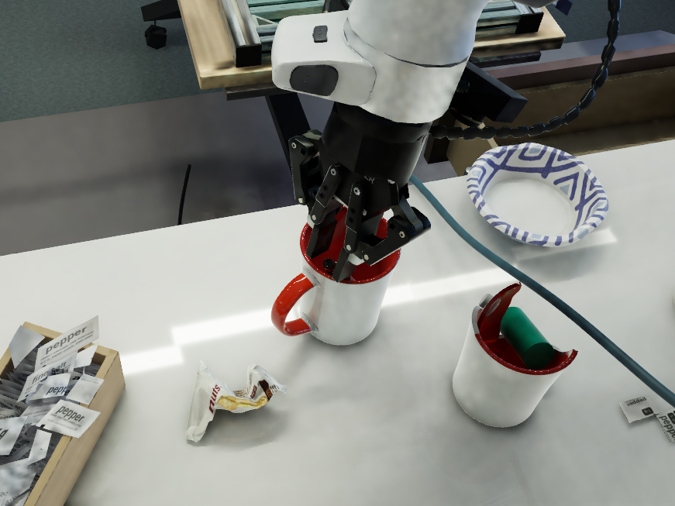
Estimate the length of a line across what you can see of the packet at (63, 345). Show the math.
Real size ≈ 5.9 cm
Opposite edges: (35, 361), (98, 326)
Apparent size = sqrt((98 - 35)^2 + (361 - 326)^2) = 72 px
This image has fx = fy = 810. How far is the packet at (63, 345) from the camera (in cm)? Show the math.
Depth = focal length * real size / apparent size = 810 * 5.9 / 72 = 66.4 cm
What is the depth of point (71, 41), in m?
2.444
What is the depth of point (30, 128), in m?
2.187
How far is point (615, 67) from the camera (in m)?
1.180
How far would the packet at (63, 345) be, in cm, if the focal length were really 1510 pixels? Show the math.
Depth = focal length * real size / apparent size = 1510 * 5.9 / 72 = 123.7 cm
